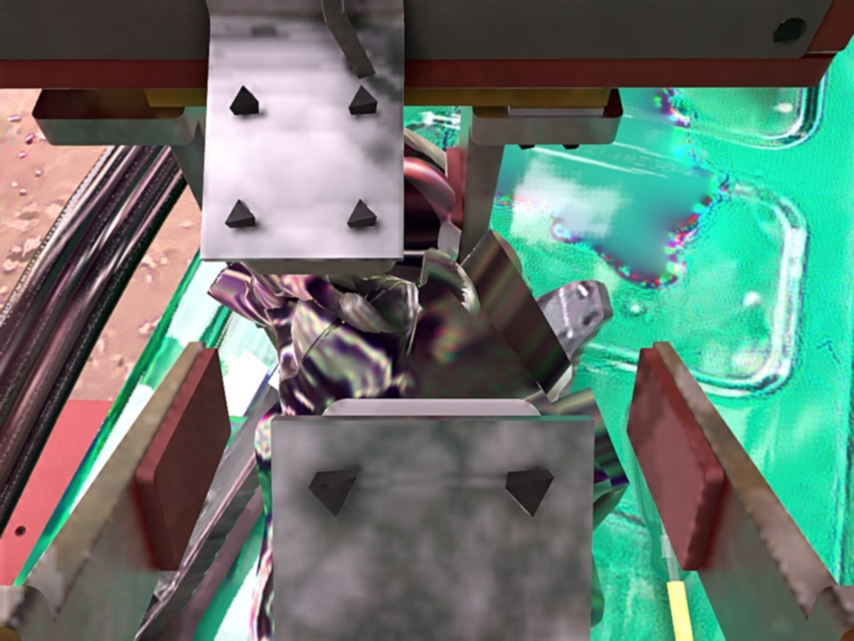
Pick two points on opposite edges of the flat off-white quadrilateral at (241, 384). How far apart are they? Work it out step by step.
Real size ≈ 1.8 cm
Edge pixels: (225, 375), (255, 392)
Apparent size = √((255 − 225)² + (392 − 375)²) = 34 px
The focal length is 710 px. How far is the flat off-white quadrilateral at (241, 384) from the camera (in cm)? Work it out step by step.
Distance from the camera = focal length × real size ÷ apparent size = 710 × 1.8 ÷ 34 = 37.6 cm
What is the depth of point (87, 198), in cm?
38.0
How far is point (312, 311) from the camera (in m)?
0.128
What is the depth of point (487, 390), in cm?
12.3
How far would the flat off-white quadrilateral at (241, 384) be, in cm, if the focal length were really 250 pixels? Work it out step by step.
Distance from the camera = focal length × real size ÷ apparent size = 250 × 1.8 ÷ 34 = 13.2 cm
